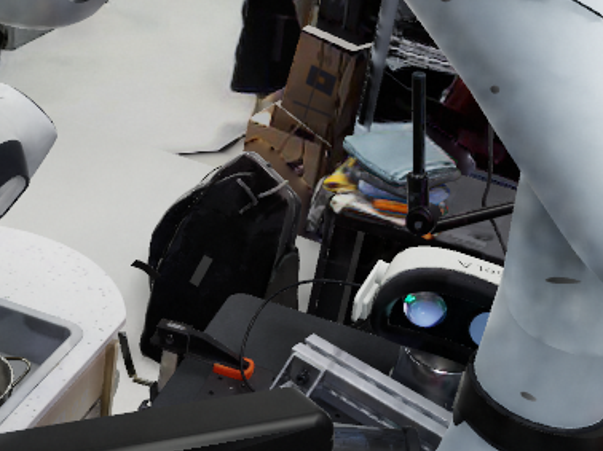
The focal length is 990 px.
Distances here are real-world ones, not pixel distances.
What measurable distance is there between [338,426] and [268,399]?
0.47 metres

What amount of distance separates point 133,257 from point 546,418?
189.2 centimetres

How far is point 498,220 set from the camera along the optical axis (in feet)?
6.71

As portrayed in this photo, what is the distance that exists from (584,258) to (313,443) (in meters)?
0.26

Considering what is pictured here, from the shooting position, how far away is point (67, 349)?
4.083 feet

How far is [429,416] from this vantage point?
0.96 m

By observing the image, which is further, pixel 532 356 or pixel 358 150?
pixel 358 150

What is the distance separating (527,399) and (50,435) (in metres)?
0.41

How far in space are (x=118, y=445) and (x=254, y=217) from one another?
5.541 feet

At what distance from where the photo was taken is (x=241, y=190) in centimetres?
207.6

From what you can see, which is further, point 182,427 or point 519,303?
point 519,303

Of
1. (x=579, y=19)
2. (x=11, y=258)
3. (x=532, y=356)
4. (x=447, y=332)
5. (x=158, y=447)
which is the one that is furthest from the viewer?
(x=11, y=258)

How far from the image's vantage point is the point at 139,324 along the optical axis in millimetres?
2270

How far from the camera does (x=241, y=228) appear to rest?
82.01 inches

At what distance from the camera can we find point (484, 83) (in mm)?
612

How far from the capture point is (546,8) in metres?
0.57

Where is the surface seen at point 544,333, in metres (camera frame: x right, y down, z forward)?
(0.173, 0.077, 0.692)

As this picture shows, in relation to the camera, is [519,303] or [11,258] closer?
[519,303]

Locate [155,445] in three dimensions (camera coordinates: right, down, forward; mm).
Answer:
(-59, 89, 401)

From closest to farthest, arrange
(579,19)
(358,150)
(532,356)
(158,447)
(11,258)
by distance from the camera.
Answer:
(158,447) < (579,19) < (532,356) < (11,258) < (358,150)

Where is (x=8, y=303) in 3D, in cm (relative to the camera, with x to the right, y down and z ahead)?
(-37.9, 10.2, 130.7)

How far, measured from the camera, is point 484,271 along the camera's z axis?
995 mm

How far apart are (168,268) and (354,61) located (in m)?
0.80
